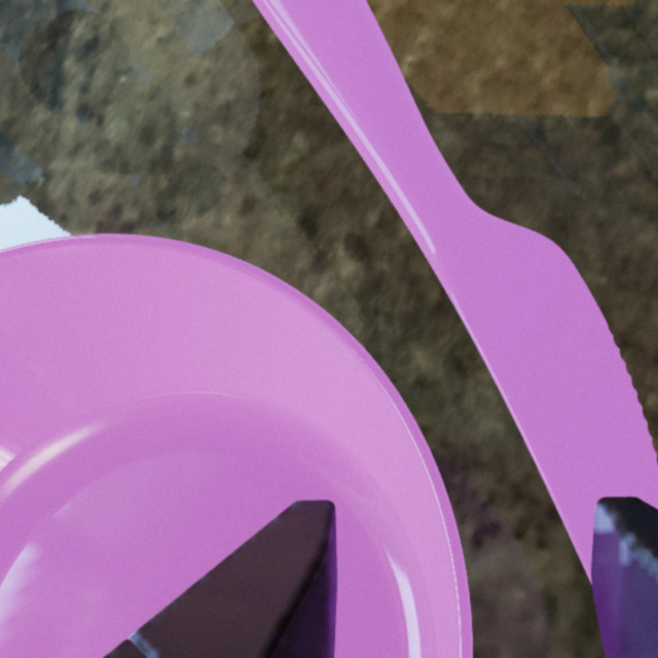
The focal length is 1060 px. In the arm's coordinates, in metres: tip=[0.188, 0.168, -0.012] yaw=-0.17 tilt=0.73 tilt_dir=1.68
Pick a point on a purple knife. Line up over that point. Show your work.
Purple knife: pixel (526, 285)
Where the gripper would land: (539, 611)
Offset right in the picture ≈ 0.002 m
Offset up in the picture ≈ 0.056 m
Picture right, in the arm's axes = (cos(yaw), sin(yaw)) = (cos(-0.17), sin(-0.17)) = (0.986, -0.169)
Picture up, in the arm's axes = (-sin(yaw), cos(yaw)) = (0.169, 0.986)
Move = offset right · picture right + offset up · picture up = 0.002 · (0.986, -0.169) + 0.056 · (0.169, 0.986) = (0.011, 0.055) m
Target = tip + move = (0.188, 0.168) + (0.011, 0.055) = (0.199, 0.223) m
Length of the move = √(0.011² + 0.055²) = 0.056 m
Lined up already (within 0.02 m)? 0.056 ≥ 0.02, so no
